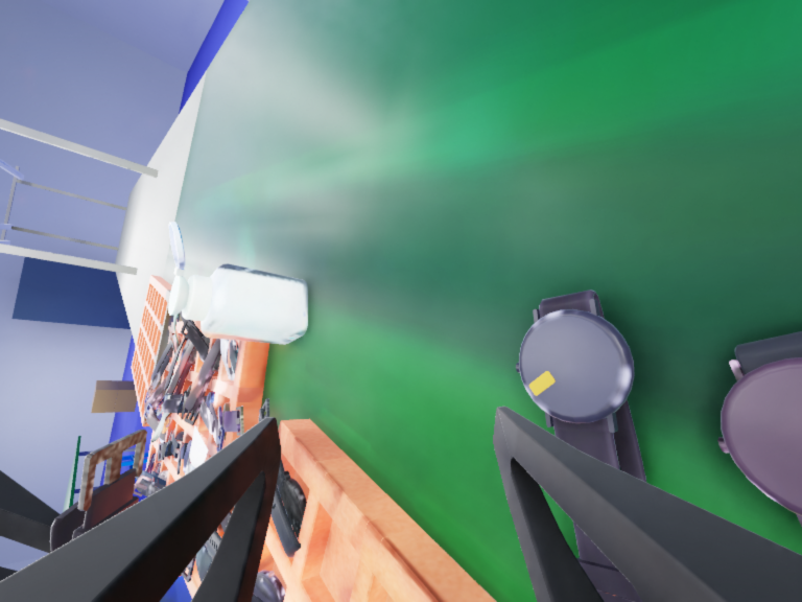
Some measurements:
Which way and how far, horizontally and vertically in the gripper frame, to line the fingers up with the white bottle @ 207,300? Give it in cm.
left: 15.4 and down: 4.5
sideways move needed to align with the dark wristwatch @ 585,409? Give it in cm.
right: 7.6
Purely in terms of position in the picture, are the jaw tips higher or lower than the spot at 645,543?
higher
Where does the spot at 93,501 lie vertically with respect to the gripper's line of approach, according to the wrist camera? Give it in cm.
down: 3.2
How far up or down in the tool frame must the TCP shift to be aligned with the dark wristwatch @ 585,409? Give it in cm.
down: 1.4
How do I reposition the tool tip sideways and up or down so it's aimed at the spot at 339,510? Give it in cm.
left: 3.1 and down: 13.6
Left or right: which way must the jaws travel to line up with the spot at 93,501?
left
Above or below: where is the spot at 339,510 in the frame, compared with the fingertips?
below
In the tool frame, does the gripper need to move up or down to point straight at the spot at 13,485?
down
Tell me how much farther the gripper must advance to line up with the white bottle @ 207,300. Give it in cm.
21.8
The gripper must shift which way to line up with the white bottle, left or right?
left
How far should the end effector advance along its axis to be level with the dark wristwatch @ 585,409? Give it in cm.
2.1
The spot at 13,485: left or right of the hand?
left
